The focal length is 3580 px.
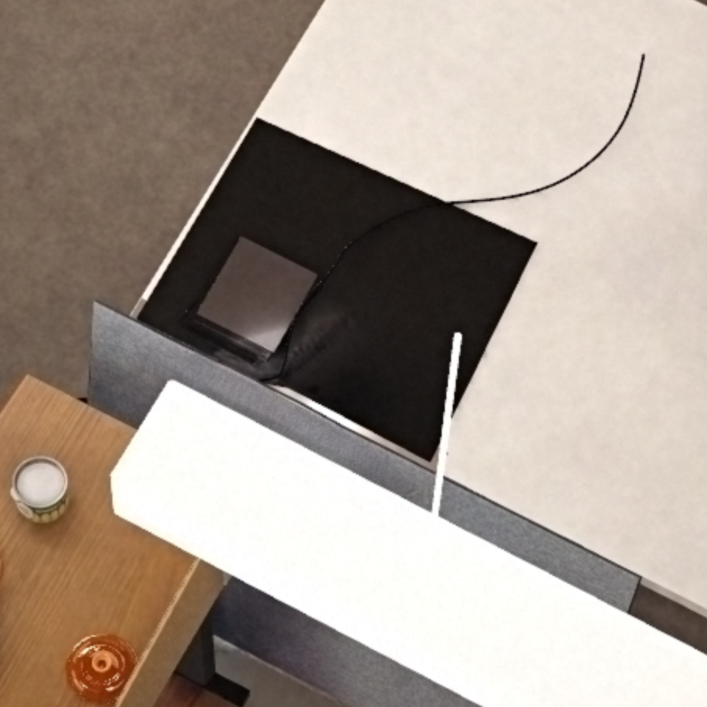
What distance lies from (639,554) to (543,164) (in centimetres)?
53.9

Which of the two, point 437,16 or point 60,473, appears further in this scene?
point 437,16

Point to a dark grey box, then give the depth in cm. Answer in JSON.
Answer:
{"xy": [258, 320], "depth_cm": 445.7}

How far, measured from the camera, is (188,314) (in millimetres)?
4470

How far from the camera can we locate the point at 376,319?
447.9cm

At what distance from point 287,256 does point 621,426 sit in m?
0.472

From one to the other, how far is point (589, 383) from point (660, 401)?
9.2 cm

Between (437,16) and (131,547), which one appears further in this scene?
(437,16)

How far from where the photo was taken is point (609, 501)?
4394mm

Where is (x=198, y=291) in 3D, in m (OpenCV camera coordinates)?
(-0.194, -0.078, 4.488)

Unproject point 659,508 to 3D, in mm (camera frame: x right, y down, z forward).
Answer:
(375, 189, 4392)

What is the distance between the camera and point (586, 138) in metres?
4.591

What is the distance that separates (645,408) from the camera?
14.580ft

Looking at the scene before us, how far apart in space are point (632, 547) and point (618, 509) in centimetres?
5.1

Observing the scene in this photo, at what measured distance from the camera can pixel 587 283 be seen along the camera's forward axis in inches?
177.55

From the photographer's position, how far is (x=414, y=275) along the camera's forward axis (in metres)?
4.505

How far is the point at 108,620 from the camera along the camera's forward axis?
4330 millimetres
